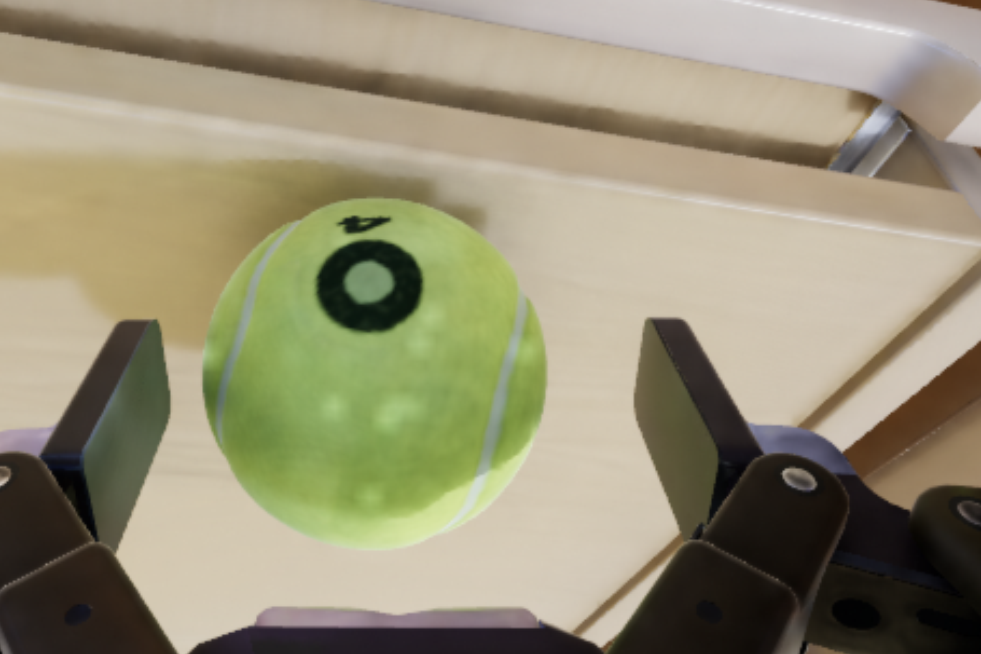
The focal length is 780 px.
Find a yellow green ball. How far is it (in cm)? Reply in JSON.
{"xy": [419, 411], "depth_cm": 12.2}
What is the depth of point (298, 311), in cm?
12.7
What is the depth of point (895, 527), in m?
0.10
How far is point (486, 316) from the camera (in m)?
0.13
